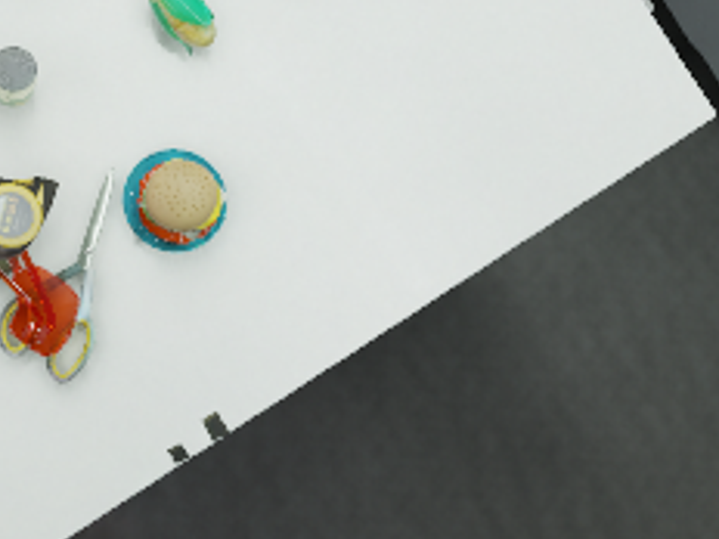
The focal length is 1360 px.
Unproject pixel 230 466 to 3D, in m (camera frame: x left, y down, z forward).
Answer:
(0.194, 0.293, 2.042)

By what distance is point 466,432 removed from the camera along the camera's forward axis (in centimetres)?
214.1

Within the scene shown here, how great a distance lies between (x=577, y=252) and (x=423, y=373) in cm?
32.5

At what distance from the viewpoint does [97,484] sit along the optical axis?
1.245 meters

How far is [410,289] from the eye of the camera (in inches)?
52.86

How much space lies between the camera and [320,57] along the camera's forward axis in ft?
4.422

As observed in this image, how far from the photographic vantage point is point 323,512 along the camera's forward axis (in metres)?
2.070

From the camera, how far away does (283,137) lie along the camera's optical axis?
1.328 metres

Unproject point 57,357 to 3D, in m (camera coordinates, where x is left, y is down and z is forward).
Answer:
(0.281, 0.083, 1.248)

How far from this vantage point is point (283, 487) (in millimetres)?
2059

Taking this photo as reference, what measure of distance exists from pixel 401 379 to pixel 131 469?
2.993 ft

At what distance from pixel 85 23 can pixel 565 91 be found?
49.3 cm

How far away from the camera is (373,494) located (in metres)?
2.092

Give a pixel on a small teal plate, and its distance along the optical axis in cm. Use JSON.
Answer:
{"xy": [159, 156], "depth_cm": 129.0}

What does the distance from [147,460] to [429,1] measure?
1.766 ft
